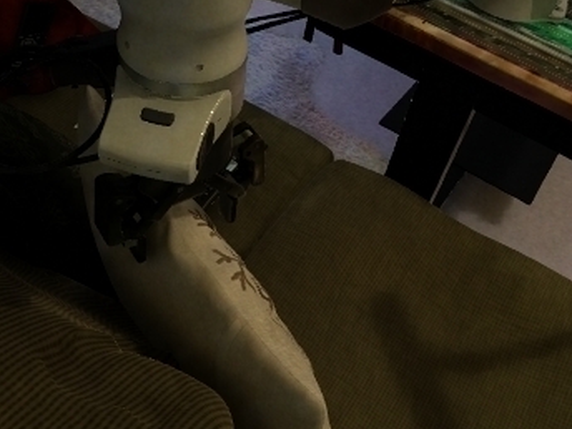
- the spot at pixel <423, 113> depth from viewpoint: 108.3 cm
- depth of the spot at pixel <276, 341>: 51.9 cm
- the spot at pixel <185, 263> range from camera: 55.4 cm
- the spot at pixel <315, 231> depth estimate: 106.1 cm
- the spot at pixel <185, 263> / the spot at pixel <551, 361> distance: 68.2 cm
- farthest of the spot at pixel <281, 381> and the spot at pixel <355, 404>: the spot at pixel <355, 404>
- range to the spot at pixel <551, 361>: 98.4 cm
